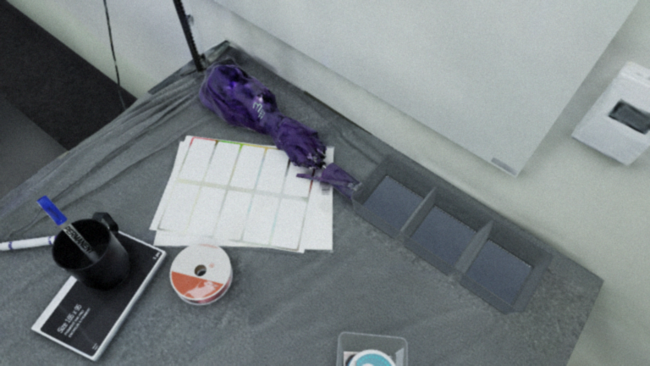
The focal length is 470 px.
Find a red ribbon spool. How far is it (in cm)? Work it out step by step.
Pixel: (185, 278)
Edge pixels: (173, 288), (229, 260)
Size in pixels = sqrt((229 - 173)^2 + (288 - 260)^2) = 63 px
Physical size: about 9.7 cm
Distance from the camera = focal length * physical size / size in pixels = 470 * 9.7 / 63 = 72.4 cm
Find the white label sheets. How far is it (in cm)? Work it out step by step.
Pixel: (243, 180)
Edge pixels: (168, 181), (315, 204)
Size in pixels = sqrt((315 - 168)^2 + (204 - 181)^2) = 149 px
Physical size: about 28.2 cm
Distance from the camera = focal length * physical size / size in pixels = 470 * 28.2 / 149 = 89.0 cm
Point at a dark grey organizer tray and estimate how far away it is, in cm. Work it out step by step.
Pixel: (480, 237)
Edge pixels: (363, 182), (536, 288)
Size in pixels = sqrt((536 - 363)^2 + (288 - 182)^2) = 203 px
Physical size: about 33.7 cm
Distance from the camera = focal length * physical size / size in pixels = 470 * 33.7 / 203 = 78.0 cm
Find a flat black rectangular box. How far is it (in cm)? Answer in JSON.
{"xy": [83, 326], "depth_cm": 72.6}
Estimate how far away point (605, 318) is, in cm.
87.4
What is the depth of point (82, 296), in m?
0.751
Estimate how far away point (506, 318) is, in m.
0.767
